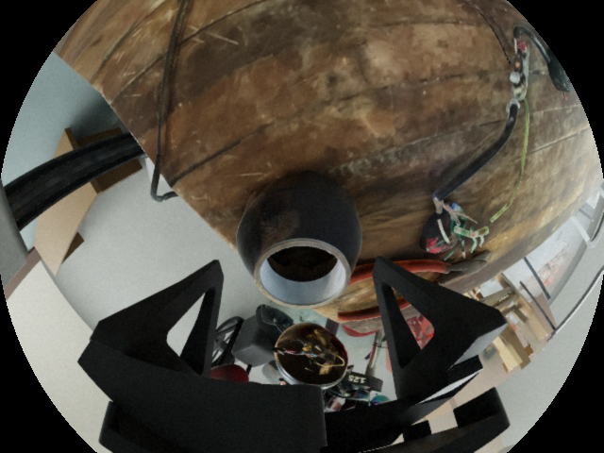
Of point (x=400, y=186) and the orange handled pliers near (x=441, y=267), which one is farther from the camera? Reply in plain English.
The orange handled pliers near (x=441, y=267) is further.
Camera distance of the black tape roll near (x=293, y=209)? Reply in plain English.
Roughly 0.10 m from the viewpoint.
Let me check the distance from point (x=407, y=237) to the dark cable near (x=158, y=164). Reply in plain English.
Roughly 0.20 m in a straight line.
So how far away from us is the dark cable near (x=158, y=164) in this picture? Reply in plain English.
Around 0.12 m.
